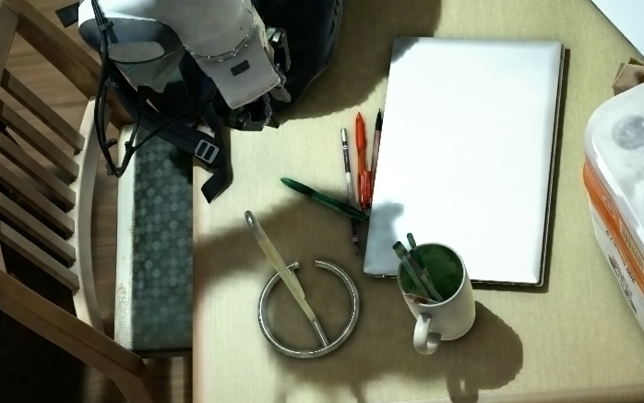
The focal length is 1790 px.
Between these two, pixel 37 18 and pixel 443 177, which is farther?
pixel 37 18

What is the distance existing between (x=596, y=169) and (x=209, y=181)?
619mm

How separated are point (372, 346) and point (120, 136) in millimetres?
732

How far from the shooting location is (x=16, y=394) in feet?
10.596

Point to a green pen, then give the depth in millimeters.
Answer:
[306, 191], 2400 millimeters

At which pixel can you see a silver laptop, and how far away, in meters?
(464, 112), 2.388 meters

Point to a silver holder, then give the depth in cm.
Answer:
(256, 231), 206.1 cm

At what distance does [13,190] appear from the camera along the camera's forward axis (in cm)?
255.6

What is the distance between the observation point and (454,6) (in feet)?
8.132

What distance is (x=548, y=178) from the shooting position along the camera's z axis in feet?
7.640

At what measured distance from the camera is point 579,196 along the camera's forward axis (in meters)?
2.333

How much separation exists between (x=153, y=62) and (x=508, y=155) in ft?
1.810

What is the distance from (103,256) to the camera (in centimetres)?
330.1

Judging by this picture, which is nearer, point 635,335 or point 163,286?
point 635,335

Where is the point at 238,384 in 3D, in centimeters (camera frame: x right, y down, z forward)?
(-10.8, 23.7, 232.7)

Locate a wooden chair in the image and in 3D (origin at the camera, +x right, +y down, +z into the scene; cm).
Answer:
(165, 273), at (-24.0, 11.0, 274.6)

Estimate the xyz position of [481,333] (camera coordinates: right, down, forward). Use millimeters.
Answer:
(203, 168, 2288)

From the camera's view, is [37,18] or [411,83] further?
[37,18]

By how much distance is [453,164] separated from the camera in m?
2.362

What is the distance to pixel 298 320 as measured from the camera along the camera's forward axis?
2.345 metres

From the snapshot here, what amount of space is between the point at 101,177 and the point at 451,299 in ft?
4.433

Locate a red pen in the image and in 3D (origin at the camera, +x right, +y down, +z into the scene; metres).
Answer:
(362,198), at (0.053, -0.004, 2.381)
